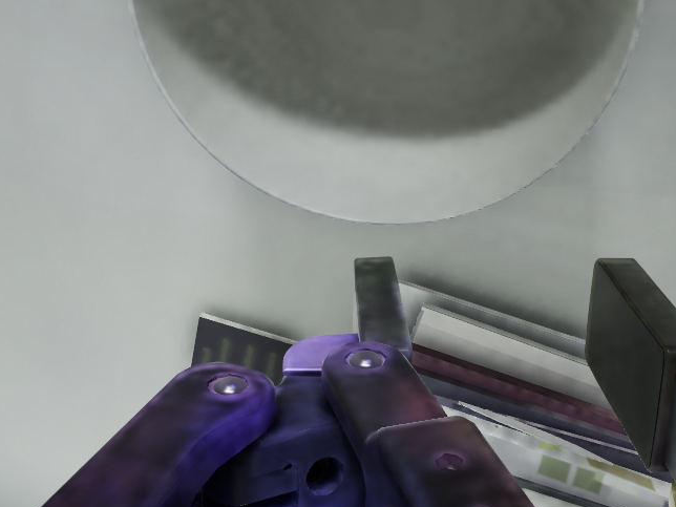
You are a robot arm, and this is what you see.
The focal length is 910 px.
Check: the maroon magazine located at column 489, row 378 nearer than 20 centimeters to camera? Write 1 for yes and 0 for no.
0
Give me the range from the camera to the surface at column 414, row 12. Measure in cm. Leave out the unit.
36.2
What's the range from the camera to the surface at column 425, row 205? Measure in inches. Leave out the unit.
13.5
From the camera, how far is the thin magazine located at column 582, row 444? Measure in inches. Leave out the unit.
16.2
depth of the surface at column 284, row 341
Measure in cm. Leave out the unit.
45.6
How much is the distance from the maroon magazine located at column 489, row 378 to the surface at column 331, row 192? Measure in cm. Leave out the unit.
12.3
